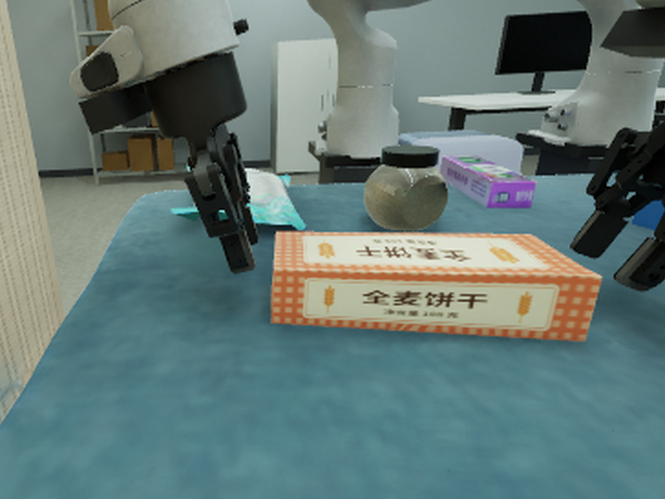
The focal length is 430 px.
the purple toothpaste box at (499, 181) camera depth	689 mm
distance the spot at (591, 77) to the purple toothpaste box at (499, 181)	527 mm
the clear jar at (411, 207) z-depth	570 mm
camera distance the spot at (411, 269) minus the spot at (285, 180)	-381 mm
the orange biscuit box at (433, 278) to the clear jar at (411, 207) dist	222 mm
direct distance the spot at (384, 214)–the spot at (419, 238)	157 mm
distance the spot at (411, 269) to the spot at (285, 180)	430 mm
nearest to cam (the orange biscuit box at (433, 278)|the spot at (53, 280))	the orange biscuit box at (433, 278)
